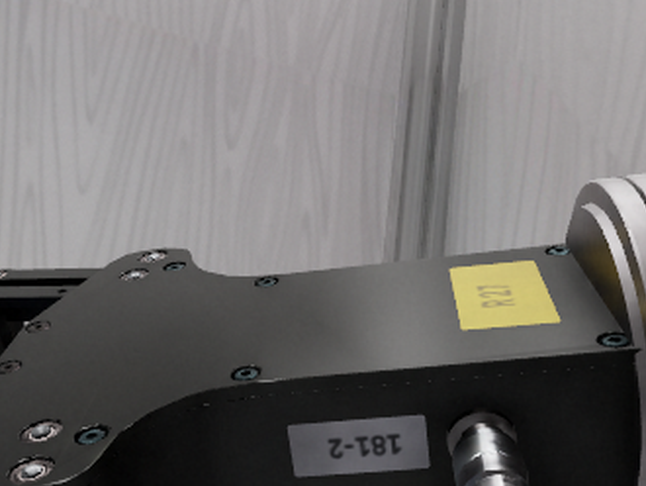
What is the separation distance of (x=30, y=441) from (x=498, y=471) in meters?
0.063

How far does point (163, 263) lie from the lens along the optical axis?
7.22 inches

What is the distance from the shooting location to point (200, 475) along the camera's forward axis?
132 millimetres

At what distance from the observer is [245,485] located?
13.4 cm

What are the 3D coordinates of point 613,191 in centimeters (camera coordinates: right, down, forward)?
(4.2, -0.7, 13.9)

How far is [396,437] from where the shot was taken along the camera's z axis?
0.131m

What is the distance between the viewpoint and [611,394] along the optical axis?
12.8 centimetres

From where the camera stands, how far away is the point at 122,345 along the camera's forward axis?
0.481ft

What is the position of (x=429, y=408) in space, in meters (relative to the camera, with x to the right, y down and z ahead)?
(0.015, 0.024, 0.130)

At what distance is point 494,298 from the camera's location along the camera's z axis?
146 millimetres

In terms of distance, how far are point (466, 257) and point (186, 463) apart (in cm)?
6.5

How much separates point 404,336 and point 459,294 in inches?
0.64

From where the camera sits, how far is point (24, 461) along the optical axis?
0.116m

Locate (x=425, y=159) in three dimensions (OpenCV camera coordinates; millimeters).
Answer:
(75, -62, 694)

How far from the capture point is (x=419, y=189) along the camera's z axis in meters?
0.690

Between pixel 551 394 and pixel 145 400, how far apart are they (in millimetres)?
57
